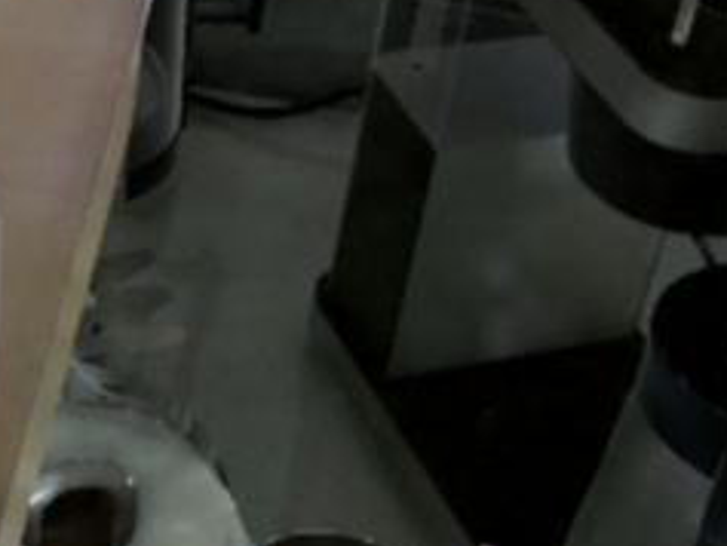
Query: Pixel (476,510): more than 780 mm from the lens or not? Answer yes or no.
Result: Yes.
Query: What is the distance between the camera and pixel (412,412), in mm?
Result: ~1155 mm.
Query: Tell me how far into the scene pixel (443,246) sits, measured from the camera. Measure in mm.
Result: ~1126 mm.
